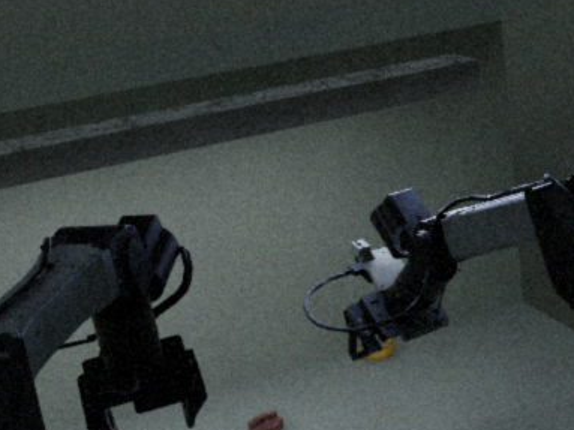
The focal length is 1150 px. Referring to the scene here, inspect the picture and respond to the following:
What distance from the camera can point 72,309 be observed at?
0.96 metres

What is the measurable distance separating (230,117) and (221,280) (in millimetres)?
420

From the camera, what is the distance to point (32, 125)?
1.64 metres

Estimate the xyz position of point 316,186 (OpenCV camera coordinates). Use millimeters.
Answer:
(48, -45, 1827)

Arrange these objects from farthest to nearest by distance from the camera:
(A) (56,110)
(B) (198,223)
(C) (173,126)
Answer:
(B) (198,223) → (A) (56,110) → (C) (173,126)

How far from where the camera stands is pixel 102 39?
2.06 metres

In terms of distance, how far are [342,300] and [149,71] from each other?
0.50m

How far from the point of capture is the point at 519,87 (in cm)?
230.2

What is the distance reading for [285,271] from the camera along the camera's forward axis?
6.039ft

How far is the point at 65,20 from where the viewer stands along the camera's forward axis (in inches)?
80.24

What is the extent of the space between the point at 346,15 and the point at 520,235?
0.68 m

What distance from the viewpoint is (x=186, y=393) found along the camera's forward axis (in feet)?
3.81

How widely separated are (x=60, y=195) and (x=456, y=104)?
65.5cm

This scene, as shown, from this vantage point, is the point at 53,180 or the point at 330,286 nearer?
the point at 53,180

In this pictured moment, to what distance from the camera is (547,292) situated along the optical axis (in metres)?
2.44

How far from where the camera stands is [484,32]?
6.149 ft

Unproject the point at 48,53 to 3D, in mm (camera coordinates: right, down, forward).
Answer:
(-417, -284, 2045)

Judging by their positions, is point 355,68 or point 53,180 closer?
point 53,180

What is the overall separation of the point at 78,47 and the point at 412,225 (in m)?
0.90

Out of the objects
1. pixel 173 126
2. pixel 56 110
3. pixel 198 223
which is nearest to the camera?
pixel 173 126

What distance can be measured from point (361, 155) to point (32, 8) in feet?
2.11

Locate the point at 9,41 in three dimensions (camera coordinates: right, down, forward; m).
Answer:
(-0.479, -0.301, 2.023)

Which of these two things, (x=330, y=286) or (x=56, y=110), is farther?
(x=330, y=286)
